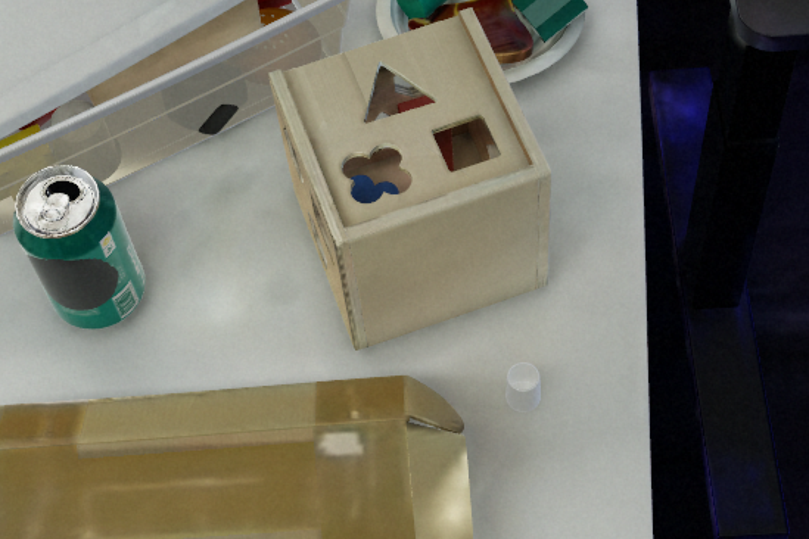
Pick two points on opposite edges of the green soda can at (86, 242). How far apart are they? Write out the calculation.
Actual span ≈ 6.4 cm
Edge pixels: (32, 266), (125, 226)
Span in pixels = √((125 − 32)² + (266 − 226)²) = 101 px
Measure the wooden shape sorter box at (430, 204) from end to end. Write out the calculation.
Actual span ≈ 18.8 cm
Edge pixels: (375, 42), (467, 312)
Span in pixels = √((467 − 375)² + (312 − 42)²) = 285 px
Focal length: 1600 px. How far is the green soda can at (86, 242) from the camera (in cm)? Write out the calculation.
Depth = focal length × actual span ÷ span in pixels = 1600 × 6.4 ÷ 101 = 101.4 cm
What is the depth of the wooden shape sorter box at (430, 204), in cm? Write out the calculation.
Depth = focal length × actual span ÷ span in pixels = 1600 × 18.8 ÷ 285 = 105.5 cm
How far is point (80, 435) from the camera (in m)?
0.92
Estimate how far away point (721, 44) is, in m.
2.09
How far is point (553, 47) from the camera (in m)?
1.16
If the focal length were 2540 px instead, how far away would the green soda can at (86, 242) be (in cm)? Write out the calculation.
Depth = focal length × actual span ÷ span in pixels = 2540 × 6.4 ÷ 101 = 161.0 cm
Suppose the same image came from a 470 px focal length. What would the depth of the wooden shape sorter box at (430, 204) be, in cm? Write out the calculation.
Depth = focal length × actual span ÷ span in pixels = 470 × 18.8 ÷ 285 = 31.0 cm
